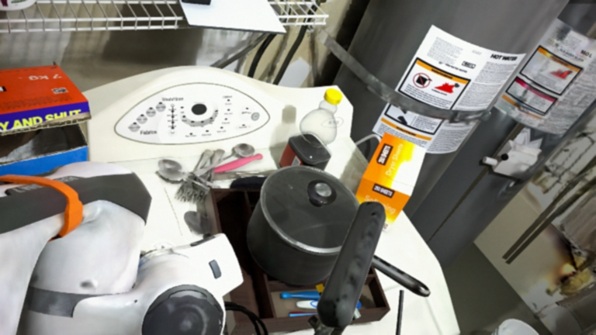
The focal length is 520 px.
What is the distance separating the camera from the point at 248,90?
1.192 metres

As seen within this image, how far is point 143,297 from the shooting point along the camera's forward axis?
434 millimetres

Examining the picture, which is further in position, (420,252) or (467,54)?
(467,54)

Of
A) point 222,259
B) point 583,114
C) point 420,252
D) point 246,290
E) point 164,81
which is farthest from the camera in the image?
point 583,114

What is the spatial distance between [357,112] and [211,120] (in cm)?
53.0

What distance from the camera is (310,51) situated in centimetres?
171.1

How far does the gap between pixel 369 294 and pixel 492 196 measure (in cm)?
123.5

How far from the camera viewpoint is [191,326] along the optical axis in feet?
1.425

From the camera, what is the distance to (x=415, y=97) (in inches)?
55.56

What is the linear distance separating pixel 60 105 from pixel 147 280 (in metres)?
0.347

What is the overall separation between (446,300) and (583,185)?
4.426ft

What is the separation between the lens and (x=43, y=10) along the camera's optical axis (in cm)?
116.3

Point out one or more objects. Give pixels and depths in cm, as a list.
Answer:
- orange box (396, 174): 114.8 cm
- pink spoon (244, 160): 119.1 cm
- gray pot (308, 267): 88.9 cm
- transparent container (317, 149): 114.0 cm

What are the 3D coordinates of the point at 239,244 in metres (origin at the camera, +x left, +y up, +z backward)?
(0.115, -0.152, -1.014)

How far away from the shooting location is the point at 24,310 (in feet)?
1.441

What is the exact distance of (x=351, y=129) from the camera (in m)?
1.572

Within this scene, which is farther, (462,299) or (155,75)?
(462,299)

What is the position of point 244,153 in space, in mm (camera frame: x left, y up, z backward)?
(125, 34, -1210)
